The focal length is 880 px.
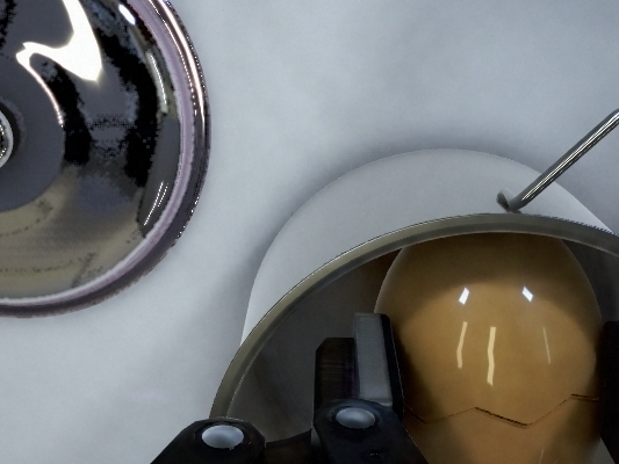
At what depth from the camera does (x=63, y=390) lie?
22.0 centimetres

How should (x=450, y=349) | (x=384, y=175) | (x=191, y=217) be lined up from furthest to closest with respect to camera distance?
(x=191, y=217)
(x=384, y=175)
(x=450, y=349)

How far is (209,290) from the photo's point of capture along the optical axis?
0.695ft

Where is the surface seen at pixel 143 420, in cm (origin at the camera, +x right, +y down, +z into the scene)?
(-4.2, 4.8, 22.2)

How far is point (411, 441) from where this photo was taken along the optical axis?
0.116 m

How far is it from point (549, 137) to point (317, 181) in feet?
0.175

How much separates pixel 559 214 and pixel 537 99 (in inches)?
2.09

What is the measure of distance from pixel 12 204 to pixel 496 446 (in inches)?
4.50

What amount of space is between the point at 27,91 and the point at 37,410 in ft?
0.275

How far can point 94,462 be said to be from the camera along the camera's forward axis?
22.6 cm

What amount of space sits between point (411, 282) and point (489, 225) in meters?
0.024

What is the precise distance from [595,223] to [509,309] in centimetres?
2.7

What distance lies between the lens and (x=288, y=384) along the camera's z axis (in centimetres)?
21.8

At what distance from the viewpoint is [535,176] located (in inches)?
7.30

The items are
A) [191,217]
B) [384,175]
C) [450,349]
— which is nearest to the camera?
[450,349]

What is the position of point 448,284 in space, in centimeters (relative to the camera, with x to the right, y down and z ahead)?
(2.4, 0.9, 15.1)

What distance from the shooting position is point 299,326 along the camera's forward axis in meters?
0.213

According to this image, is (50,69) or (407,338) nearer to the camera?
(407,338)

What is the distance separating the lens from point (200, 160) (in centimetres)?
20.1

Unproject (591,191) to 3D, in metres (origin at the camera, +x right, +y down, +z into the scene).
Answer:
(0.065, -0.009, 0.204)

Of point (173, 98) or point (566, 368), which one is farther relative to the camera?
point (173, 98)

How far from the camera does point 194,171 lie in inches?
7.94
